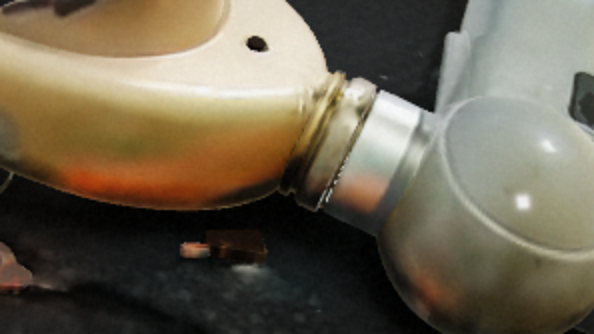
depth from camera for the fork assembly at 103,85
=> 23.5 cm
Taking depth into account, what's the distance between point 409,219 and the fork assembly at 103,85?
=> 8.7 cm
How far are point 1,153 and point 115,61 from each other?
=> 4.1 cm
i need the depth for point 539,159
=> 25.0 cm
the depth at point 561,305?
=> 24.7 cm
